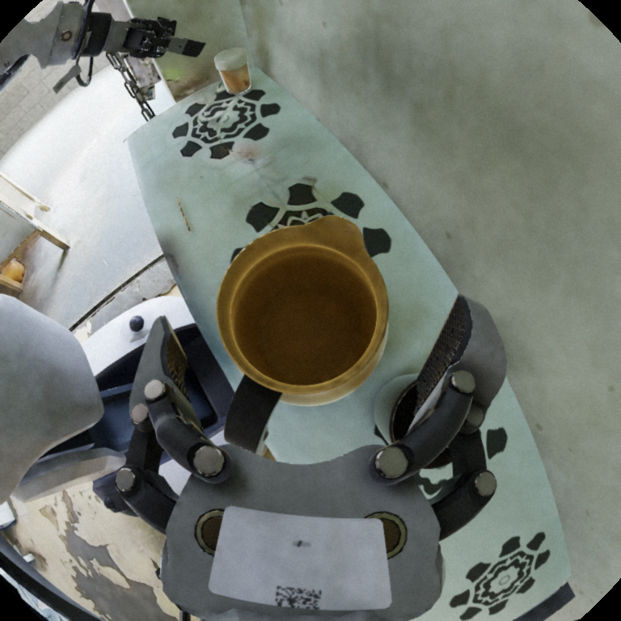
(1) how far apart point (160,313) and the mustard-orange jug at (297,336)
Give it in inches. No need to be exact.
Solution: 23 in.
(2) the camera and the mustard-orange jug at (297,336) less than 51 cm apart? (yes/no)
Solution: Yes.
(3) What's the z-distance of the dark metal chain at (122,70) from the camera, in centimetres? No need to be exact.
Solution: 29 cm.
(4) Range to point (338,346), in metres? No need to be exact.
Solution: 0.27 m.
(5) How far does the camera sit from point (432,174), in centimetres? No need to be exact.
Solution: 21 cm.
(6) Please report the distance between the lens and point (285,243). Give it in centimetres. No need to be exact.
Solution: 18 cm.
